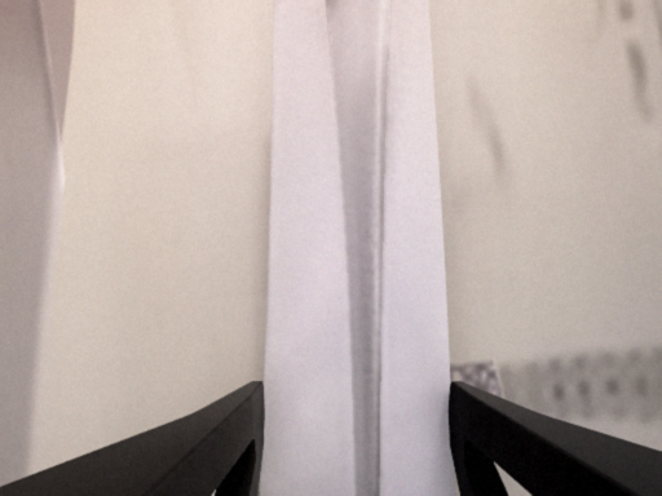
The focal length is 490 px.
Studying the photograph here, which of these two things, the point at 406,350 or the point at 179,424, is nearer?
the point at 179,424

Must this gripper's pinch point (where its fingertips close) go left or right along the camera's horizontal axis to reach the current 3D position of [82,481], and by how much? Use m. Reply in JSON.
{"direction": "left", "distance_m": 0.033}

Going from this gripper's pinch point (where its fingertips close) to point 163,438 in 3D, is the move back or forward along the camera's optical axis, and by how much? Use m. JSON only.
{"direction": "back", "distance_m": 0.050}

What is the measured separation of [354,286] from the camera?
0.416 feet

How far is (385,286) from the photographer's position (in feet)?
0.394

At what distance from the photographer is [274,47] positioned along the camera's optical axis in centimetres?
14.0

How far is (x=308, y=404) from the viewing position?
0.385 feet

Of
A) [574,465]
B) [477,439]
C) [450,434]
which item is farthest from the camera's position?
[450,434]

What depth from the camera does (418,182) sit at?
0.129 meters

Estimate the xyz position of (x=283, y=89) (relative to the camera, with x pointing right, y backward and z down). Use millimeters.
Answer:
(-13, -136, -44)

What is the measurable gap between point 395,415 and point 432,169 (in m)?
0.064

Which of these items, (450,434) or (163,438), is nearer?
(163,438)

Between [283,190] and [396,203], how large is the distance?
0.098 ft

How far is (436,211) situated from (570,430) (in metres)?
0.068

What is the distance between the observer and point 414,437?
0.116m

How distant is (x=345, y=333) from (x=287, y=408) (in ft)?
0.075

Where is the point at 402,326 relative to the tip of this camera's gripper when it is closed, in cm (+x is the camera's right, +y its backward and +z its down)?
(1.1, 0.0, -1.9)

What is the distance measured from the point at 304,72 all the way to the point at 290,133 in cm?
1.7

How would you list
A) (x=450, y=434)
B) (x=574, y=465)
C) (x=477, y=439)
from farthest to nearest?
(x=450, y=434)
(x=477, y=439)
(x=574, y=465)

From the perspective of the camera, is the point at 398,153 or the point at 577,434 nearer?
the point at 577,434

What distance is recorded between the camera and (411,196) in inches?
5.01

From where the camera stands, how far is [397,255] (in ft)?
0.402

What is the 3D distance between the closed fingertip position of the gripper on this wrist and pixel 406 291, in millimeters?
30

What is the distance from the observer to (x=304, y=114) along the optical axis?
13.1cm

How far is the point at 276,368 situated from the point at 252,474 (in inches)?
1.01

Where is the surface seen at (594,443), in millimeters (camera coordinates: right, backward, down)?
(36, -68, 27)

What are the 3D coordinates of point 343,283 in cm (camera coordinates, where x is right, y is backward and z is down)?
(0.3, -12.0, 0.9)
